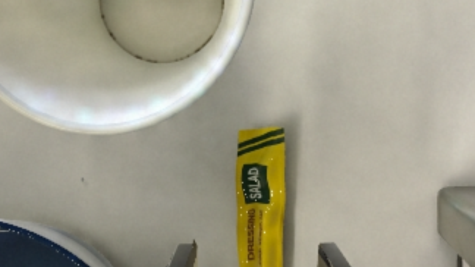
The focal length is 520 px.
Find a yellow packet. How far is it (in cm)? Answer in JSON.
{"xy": [255, 169], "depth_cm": 26.3}
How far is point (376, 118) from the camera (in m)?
0.263
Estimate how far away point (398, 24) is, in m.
0.256
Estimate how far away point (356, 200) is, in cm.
26.9
